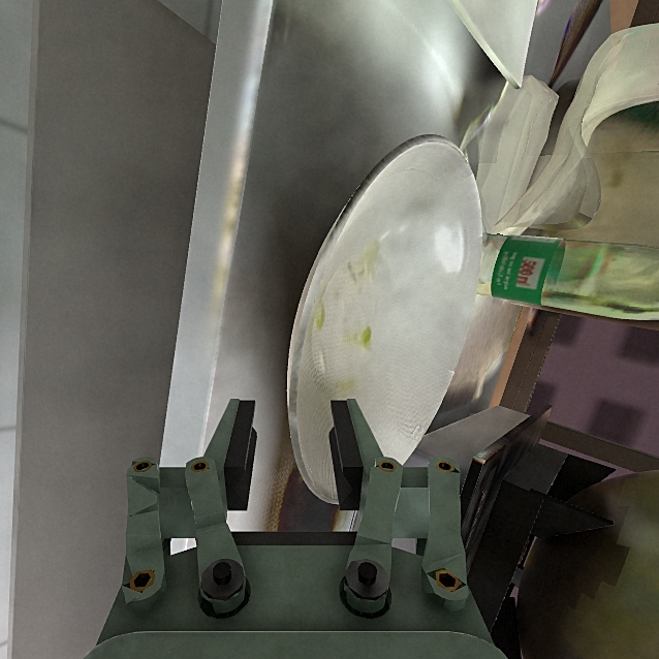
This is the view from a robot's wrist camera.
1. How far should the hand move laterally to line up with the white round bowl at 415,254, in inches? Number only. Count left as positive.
-3.9
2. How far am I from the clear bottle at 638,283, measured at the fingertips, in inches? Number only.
12.2
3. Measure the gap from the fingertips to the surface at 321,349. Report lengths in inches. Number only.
3.9
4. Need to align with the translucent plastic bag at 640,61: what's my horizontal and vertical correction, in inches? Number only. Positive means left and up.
[-11.6, 7.7]
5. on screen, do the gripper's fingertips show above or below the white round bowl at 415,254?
below
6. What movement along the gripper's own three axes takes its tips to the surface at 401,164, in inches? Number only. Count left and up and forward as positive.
[-2.3, 4.4, 3.2]
